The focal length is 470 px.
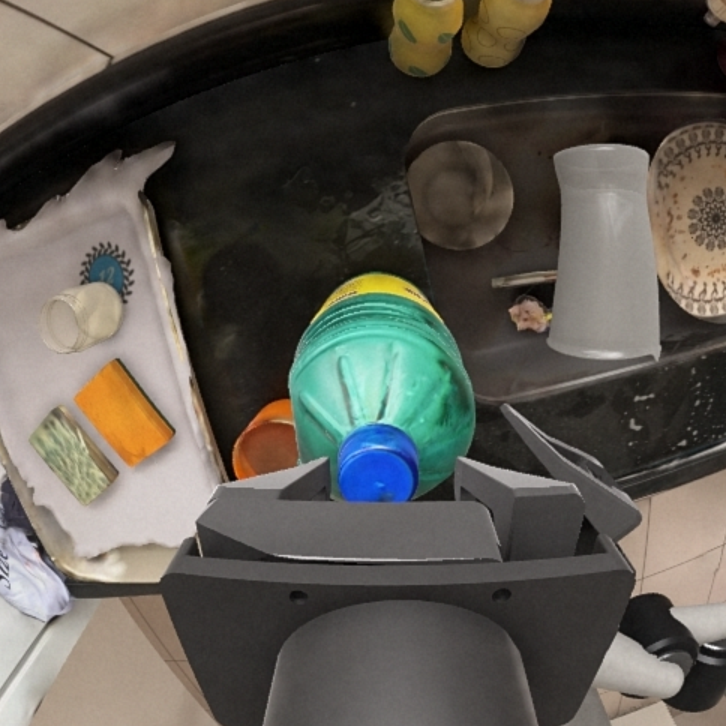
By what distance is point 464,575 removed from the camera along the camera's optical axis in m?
0.083

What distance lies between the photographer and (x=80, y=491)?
1.584 ft

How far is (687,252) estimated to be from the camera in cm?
49.4

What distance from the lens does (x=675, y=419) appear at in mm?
476

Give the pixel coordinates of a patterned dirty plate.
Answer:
(713,185)

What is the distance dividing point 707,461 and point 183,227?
2.174ft

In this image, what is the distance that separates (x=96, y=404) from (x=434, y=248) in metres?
0.439

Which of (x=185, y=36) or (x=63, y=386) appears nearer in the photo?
(x=185, y=36)

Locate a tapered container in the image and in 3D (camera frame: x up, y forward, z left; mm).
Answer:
[603, 257], at (116, 448, -255)

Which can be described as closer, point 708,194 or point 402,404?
point 402,404

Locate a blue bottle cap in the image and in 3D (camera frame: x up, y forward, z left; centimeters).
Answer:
(372, 462), at (-3.8, 17.8, -0.4)

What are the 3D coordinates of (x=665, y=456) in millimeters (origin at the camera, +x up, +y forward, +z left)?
(-113, 491, -375)

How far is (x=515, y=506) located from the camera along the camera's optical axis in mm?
108

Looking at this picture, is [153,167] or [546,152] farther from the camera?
[546,152]

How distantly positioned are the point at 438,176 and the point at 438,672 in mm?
565

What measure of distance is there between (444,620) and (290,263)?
40.1 cm

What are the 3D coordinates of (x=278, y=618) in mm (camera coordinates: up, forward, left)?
(-52, 86, 18)

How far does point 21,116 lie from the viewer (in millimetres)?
309

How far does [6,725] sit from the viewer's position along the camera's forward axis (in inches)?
15.74

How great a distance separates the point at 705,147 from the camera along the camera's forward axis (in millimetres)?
440
